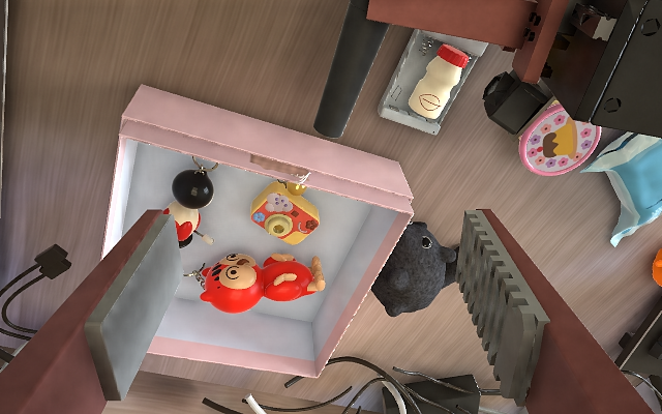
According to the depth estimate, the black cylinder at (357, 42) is 226 mm from the camera.
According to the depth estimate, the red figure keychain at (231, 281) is 374 mm from the camera.
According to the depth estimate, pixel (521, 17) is 200 mm from the camera.
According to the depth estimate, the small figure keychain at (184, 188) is 337 mm from the camera.
